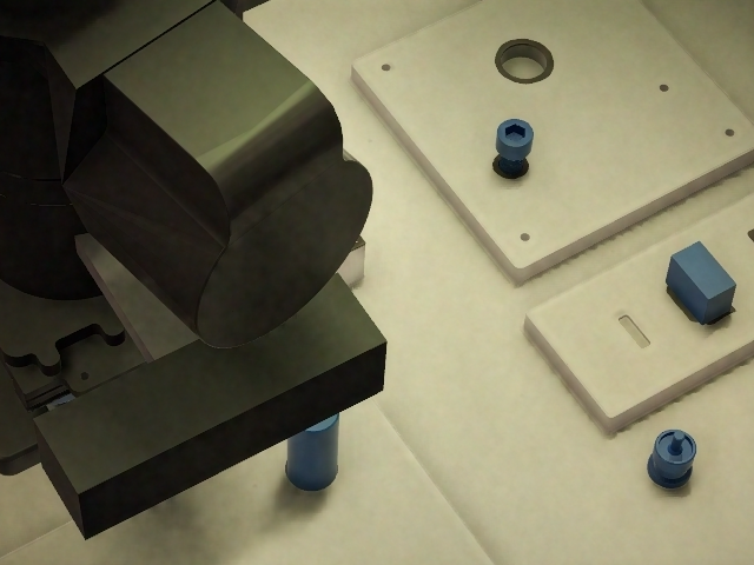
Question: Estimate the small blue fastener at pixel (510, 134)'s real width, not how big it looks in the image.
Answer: 13 mm

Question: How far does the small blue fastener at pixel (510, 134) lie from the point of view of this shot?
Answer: 761 mm

